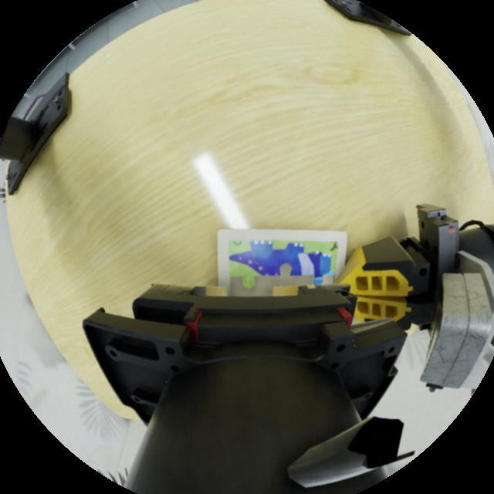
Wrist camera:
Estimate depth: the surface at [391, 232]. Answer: 14.4 cm.
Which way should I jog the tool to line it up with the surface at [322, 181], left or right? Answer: Right.
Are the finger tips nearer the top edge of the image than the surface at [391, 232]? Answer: No.
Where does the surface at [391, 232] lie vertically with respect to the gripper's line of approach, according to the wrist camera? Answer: Up: 4.9 cm.
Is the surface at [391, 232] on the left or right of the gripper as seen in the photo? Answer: Right.
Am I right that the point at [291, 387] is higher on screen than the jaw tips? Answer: No.
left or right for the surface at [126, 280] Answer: Left.
